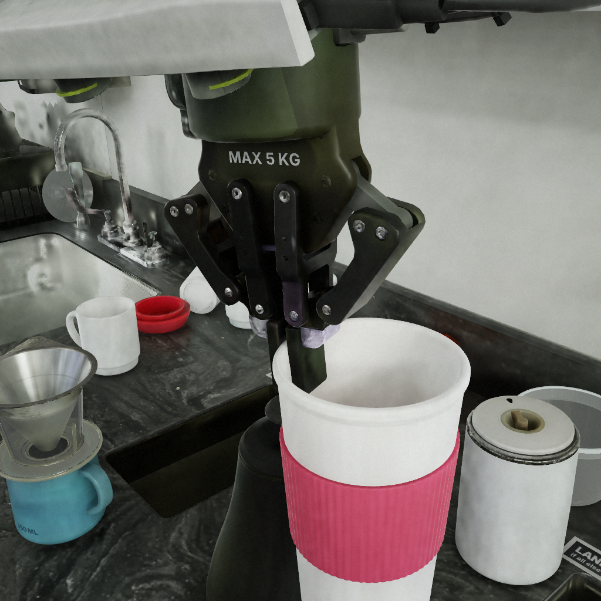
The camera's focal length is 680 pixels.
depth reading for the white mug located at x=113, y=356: 0.915 m
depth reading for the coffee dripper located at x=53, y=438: 0.593 m
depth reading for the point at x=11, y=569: 0.613 m
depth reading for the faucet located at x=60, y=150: 1.224 m
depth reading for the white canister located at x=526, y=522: 0.551 m
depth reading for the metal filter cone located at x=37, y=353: 0.645 m
